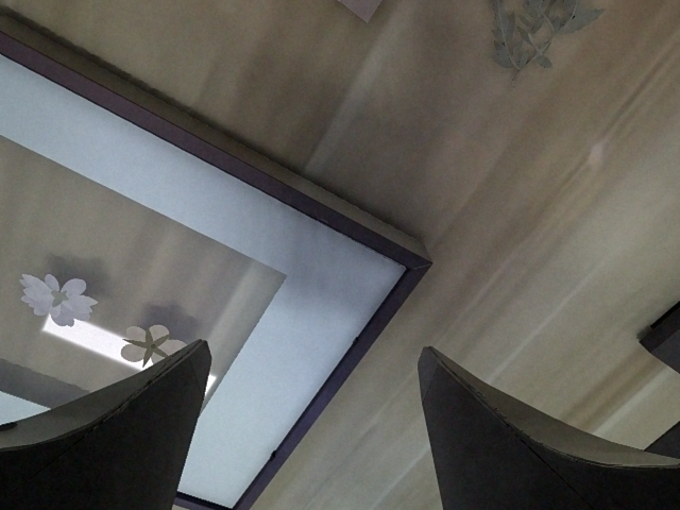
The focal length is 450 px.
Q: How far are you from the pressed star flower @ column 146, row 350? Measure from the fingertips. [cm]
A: 13.9 cm
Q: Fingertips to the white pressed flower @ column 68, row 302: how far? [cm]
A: 15.3 cm
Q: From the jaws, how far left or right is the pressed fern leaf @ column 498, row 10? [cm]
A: 7.5 cm right
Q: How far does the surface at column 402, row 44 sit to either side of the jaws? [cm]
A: 3.5 cm right
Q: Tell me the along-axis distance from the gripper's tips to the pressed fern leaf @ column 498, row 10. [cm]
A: 12.7 cm
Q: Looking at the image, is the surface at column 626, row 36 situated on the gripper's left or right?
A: right
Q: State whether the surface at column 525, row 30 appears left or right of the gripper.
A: right
